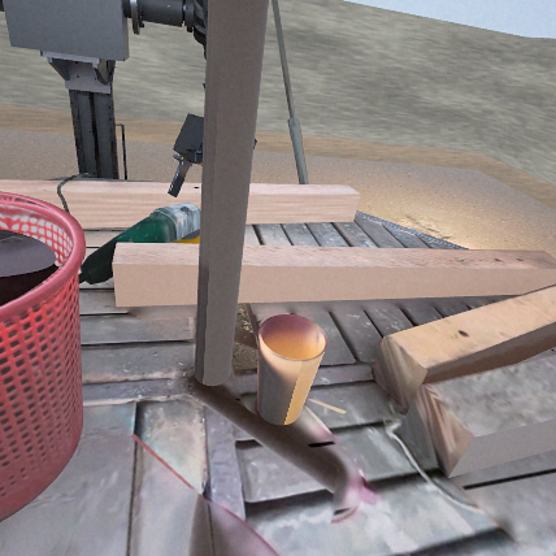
For this image, determine the depth of the grey wooden beam seen at <520, 417>. Measure in mm. Just the number. -> 446
Would you say the light brown wooden beam seen at <526, 335> sits under 1000 millimeters away from the camera? Return a boolean. -> true
How far does the camera sit from the grey pipe seen at <298, 148>? Measure in mm. Just the number. -> 1330
how far away is the surface at <209, 95> from the camera in this shot
Measure in mm. Just the number. -> 341
Tell which is farther away: the surface at <59, 242> or the thick wooden beam seen at <483, 269>. -> thick wooden beam seen at <483, 269>
What's the camera's distance to the surface at <109, 209>? Measure in mm. Just the number. -> 832
